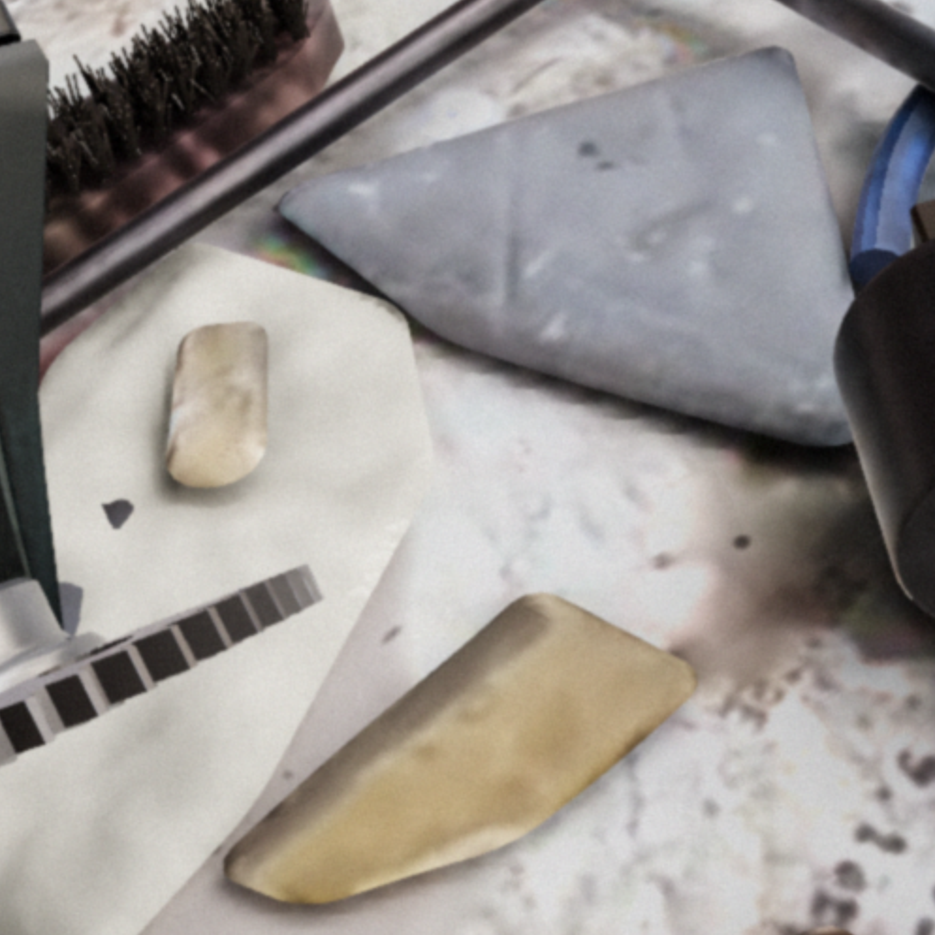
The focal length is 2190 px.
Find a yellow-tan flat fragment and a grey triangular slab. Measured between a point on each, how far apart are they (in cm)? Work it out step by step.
Yellow-tan flat fragment: at (602, 698), depth ≈ 32.9 cm
Grey triangular slab: at (572, 264), depth ≈ 39.7 cm
Offset across the image ≈ 6.6 cm
Depth offset = 39.7 − 32.9 = 6.8 cm
Distance = √(offset across the image² + depth offset²) = √(6.6² + 6.8²) = 9.5 cm
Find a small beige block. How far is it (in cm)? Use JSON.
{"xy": [200, 456], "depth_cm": 38.0}
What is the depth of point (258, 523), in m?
0.371
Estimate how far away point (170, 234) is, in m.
0.420
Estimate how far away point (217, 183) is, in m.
0.423
